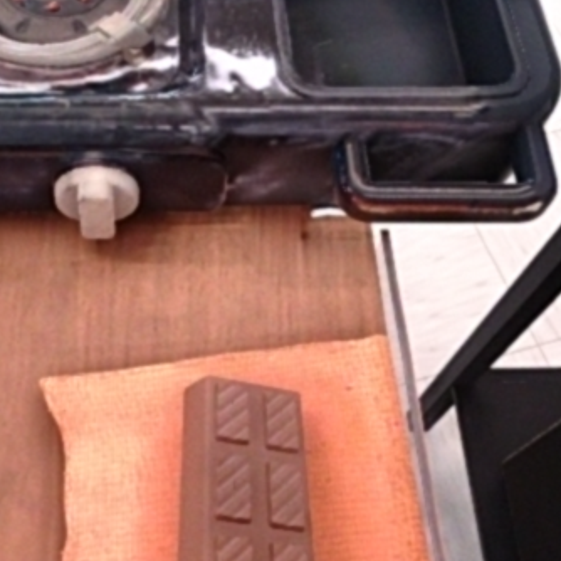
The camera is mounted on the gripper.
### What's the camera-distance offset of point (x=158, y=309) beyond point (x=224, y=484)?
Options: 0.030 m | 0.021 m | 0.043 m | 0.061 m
0.061 m

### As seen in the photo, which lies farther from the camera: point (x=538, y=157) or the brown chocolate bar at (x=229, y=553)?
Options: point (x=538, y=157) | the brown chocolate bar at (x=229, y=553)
point (x=538, y=157)

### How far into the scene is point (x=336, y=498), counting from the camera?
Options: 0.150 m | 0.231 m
0.231 m

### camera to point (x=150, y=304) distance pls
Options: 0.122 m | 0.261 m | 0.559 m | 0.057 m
0.261 m

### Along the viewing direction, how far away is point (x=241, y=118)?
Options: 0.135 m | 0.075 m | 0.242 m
0.242 m

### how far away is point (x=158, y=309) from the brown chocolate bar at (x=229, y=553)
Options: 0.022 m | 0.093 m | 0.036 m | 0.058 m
0.093 m

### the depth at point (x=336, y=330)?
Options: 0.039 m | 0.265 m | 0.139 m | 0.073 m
0.265 m

